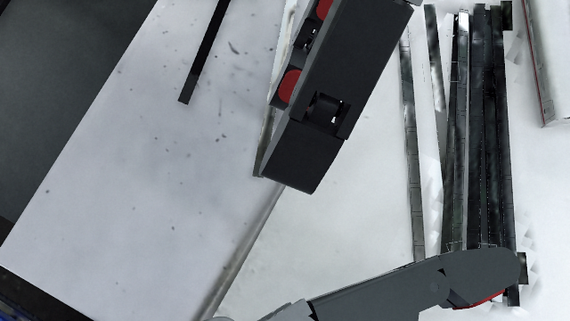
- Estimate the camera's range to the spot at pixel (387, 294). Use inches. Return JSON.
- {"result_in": 15.4}
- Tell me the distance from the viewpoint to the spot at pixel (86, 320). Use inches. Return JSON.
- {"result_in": 51.1}
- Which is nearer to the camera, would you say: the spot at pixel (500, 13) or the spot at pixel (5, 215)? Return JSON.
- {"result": "spot at pixel (500, 13)"}
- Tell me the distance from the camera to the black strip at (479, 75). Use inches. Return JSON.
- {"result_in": 22.5}
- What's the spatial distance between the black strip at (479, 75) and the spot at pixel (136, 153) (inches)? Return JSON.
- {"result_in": 12.3}
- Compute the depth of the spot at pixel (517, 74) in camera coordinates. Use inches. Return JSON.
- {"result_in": 22.7}
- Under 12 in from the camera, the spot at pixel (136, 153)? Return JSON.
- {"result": false}
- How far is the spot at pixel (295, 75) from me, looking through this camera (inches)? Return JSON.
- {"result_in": 20.4}
